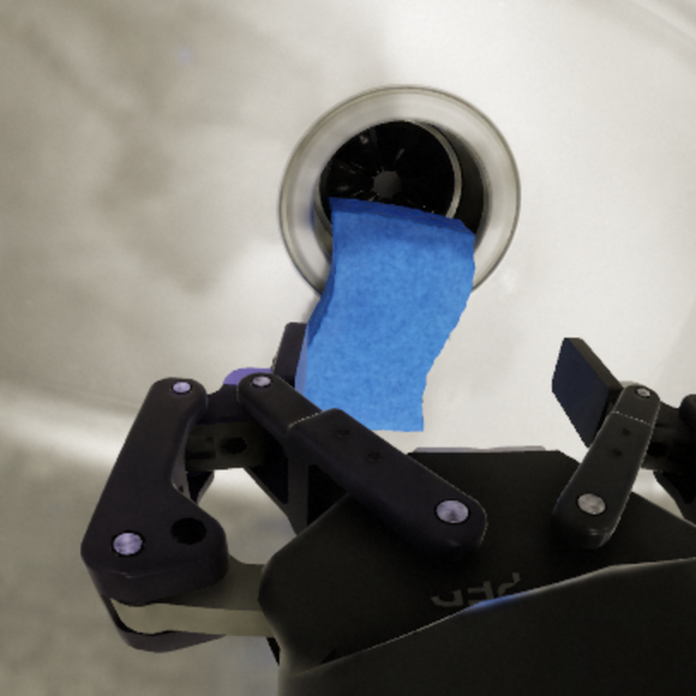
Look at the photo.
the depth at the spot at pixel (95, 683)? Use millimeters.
Approximately 173 mm.
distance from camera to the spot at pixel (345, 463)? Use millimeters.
Approximately 84 mm.
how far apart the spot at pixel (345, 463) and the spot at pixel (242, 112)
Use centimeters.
Approximately 16.4 cm.
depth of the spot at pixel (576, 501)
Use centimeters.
Approximately 7.5 cm.
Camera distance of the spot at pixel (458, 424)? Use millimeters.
Approximately 293 mm.
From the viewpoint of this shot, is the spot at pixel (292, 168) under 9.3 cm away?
No.
